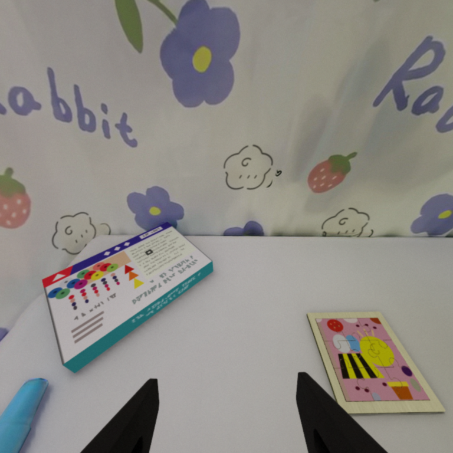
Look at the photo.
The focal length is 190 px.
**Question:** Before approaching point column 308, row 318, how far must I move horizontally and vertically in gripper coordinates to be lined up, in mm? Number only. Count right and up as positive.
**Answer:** (+118, -106)

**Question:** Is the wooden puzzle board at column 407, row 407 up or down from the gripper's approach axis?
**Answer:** down

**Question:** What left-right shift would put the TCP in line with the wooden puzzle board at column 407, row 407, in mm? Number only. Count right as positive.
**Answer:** +189

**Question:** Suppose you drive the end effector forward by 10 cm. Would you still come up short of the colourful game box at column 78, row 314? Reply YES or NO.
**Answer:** YES

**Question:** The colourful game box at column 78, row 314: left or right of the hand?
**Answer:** left

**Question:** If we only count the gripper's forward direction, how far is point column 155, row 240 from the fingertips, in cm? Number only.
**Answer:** 29.9

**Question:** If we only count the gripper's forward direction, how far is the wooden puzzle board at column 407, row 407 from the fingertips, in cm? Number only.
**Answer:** 9.7

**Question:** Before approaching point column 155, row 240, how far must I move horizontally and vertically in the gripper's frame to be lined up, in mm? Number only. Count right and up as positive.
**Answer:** (-139, -21)

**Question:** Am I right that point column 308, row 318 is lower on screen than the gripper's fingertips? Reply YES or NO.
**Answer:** NO

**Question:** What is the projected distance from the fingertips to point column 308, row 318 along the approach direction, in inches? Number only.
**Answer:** 7.2

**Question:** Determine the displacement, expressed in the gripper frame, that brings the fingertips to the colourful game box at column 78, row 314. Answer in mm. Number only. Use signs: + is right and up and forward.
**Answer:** (-199, -87, +167)

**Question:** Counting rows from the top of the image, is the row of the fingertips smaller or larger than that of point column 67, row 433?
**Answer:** smaller

